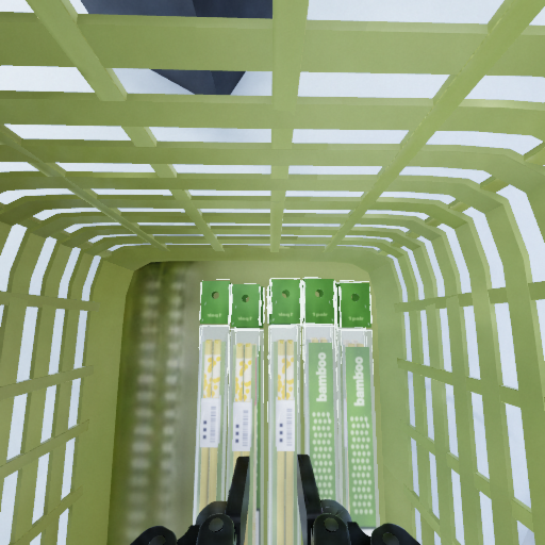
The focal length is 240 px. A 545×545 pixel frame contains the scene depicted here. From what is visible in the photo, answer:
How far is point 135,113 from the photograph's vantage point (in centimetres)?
7.2

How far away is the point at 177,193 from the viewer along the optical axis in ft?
0.368

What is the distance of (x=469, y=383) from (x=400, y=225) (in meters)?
0.092

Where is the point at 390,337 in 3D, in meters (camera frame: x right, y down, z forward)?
(0.095, 0.053, 0.195)

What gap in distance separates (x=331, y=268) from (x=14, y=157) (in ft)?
0.662

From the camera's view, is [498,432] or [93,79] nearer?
[93,79]

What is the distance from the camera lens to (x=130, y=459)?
0.652 ft

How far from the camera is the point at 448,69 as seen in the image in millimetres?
60

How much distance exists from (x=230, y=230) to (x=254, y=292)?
69 mm

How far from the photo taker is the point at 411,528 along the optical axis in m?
0.166

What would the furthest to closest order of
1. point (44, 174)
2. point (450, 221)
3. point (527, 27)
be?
point (450, 221)
point (44, 174)
point (527, 27)

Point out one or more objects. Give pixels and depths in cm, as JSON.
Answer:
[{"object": "chopstick pack", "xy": [287, 341], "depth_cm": 19.1}, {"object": "green plastic basket", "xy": [104, 504], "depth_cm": 19.0}]

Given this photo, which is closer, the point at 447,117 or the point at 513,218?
the point at 447,117

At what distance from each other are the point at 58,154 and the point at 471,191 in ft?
0.546

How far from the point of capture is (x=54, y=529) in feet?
0.497

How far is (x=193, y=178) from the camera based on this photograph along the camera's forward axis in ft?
0.333

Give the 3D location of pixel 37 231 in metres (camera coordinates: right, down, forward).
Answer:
(-0.131, -0.023, 0.134)

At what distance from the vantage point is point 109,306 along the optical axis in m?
0.195
